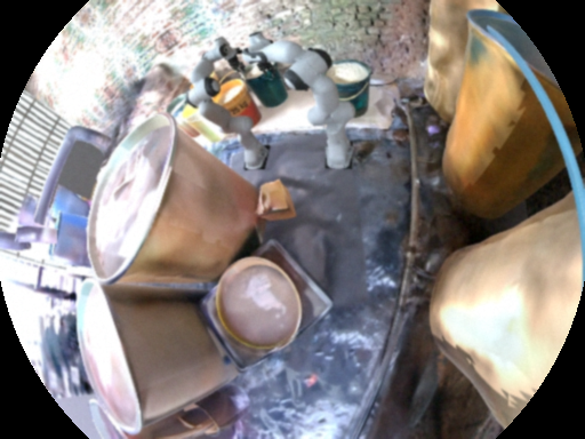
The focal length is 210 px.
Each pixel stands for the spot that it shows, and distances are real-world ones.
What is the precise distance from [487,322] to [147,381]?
3.626 ft

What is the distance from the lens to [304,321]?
32.95 inches

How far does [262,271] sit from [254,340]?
0.339 m

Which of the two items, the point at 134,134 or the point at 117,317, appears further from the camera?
the point at 134,134

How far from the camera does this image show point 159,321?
698mm

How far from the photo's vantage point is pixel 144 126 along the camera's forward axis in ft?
2.701

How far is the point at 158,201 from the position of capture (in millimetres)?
536

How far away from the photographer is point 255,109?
4.916 ft

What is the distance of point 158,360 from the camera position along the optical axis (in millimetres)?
560

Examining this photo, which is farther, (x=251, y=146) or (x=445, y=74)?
(x=251, y=146)

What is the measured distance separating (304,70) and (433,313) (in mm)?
1172

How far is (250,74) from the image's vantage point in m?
1.387

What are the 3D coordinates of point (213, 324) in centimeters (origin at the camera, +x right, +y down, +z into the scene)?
(-41.3, 54.4, 92.1)

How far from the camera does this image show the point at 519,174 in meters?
0.382

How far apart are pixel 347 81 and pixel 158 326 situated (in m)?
1.687

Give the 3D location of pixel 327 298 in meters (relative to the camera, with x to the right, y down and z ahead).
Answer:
(0.146, 0.332, 0.808)

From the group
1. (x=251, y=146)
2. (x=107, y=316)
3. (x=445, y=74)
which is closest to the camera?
(x=107, y=316)
